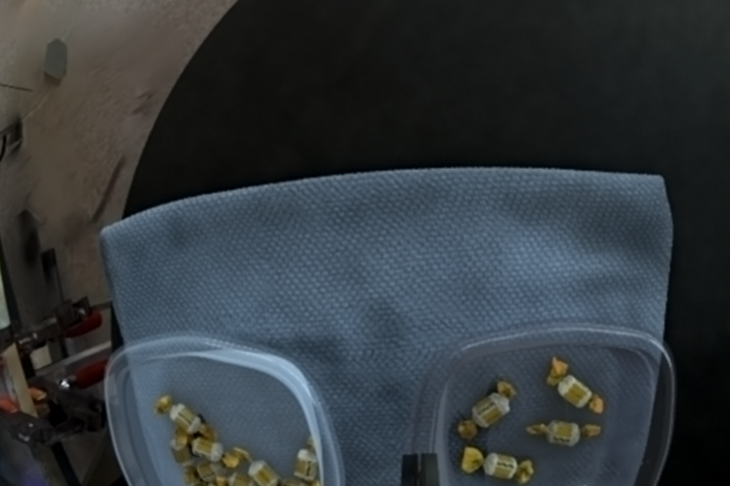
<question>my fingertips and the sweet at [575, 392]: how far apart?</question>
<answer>143 millimeters</answer>
